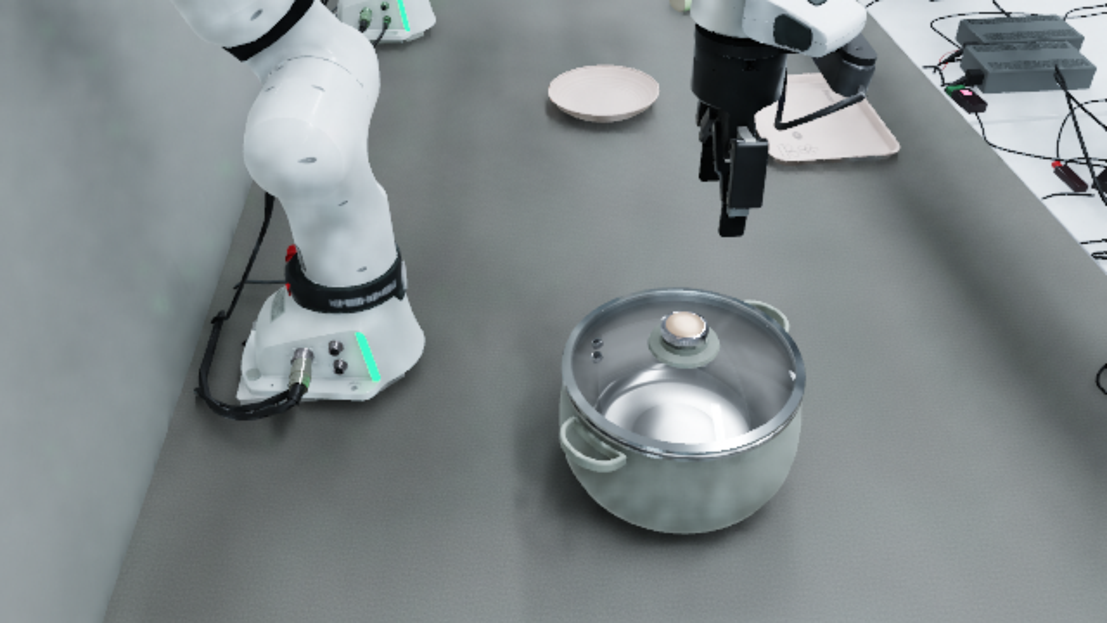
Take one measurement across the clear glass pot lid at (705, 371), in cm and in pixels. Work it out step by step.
Real span ≈ 24.3 cm
Opposite edges: (562, 371), (805, 371)
Span in the image = 805 - 562 = 243 px
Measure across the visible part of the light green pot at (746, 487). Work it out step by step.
Real span ≈ 23.1 cm
Opposite edges: (563, 450), (788, 473)
Span in the image = √((788 - 563)² + (473 - 450)²) = 226 px
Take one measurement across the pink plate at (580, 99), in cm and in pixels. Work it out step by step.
Real span ≈ 20.0 cm
Opposite edges: (548, 94), (659, 94)
Span in the image = 659 - 548 = 111 px
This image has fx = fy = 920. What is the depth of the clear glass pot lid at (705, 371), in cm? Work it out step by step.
Distance = focal length × real span / span in the image = 920 × 24.3 / 243 = 92.0 cm
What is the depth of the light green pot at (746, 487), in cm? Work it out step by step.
Distance = focal length × real span / span in the image = 920 × 23.1 / 226 = 94.0 cm
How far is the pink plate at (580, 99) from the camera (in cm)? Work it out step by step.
Distance = focal length × real span / span in the image = 920 × 20.0 / 111 = 165.8 cm
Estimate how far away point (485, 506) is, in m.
0.985
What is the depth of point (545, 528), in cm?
96.0
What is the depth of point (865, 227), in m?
1.362
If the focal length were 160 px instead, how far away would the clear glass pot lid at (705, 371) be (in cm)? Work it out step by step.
Distance = focal length × real span / span in the image = 160 × 24.3 / 243 = 16.0 cm
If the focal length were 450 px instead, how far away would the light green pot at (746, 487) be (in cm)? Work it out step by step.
Distance = focal length × real span / span in the image = 450 × 23.1 / 226 = 46.0 cm
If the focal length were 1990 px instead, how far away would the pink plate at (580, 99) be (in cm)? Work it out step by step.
Distance = focal length × real span / span in the image = 1990 × 20.0 / 111 = 358.6 cm
